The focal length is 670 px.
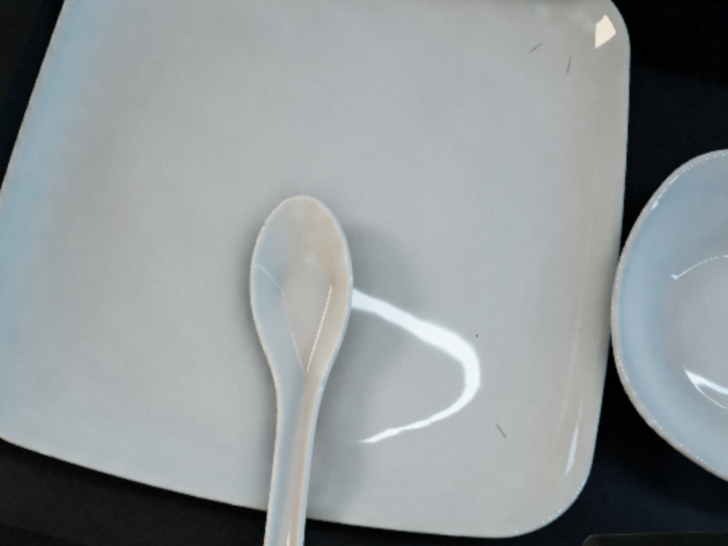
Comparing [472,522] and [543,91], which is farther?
[543,91]

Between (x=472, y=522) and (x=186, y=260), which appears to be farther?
(x=186, y=260)

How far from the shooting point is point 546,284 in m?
0.272

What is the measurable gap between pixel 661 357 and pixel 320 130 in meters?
0.164

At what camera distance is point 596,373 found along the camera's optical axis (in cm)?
24.8

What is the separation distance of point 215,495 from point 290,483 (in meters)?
0.026

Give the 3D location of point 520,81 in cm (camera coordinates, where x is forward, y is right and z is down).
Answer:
(29.8, 6.6, -8.1)

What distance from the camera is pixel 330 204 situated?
0.899 feet

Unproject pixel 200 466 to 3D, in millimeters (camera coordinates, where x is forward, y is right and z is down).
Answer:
(234, -59, 70)

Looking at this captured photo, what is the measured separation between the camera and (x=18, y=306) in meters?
0.246

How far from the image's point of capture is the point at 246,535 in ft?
0.791

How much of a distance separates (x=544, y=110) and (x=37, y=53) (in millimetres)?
210

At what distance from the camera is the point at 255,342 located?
256mm

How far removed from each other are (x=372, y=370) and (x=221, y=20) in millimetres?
167

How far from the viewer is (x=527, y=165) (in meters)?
0.287

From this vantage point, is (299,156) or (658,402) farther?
(299,156)

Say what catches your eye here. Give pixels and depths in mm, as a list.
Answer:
- white spoon (299, 362): 252 mm

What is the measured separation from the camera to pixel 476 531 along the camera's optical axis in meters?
0.224
